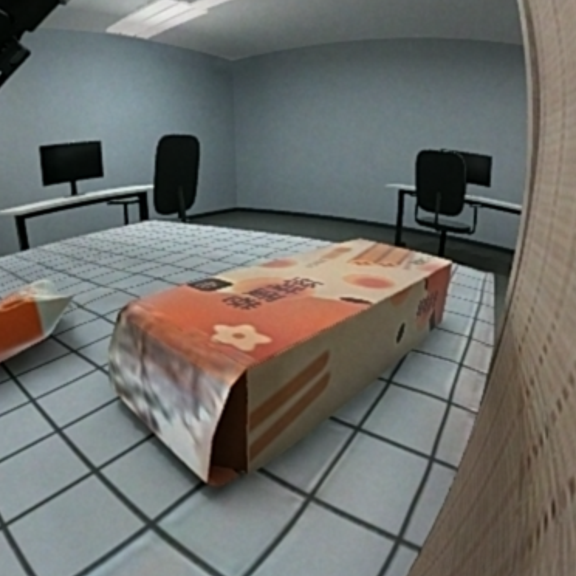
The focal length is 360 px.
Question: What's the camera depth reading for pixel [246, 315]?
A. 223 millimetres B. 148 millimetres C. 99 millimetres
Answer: B

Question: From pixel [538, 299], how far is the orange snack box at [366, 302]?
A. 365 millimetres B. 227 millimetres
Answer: B

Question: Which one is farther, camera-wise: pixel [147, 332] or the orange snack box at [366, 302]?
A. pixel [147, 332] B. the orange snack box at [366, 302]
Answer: B

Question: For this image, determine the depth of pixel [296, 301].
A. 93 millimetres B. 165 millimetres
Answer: B

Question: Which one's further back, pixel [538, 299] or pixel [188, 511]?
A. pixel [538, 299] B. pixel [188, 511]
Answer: A

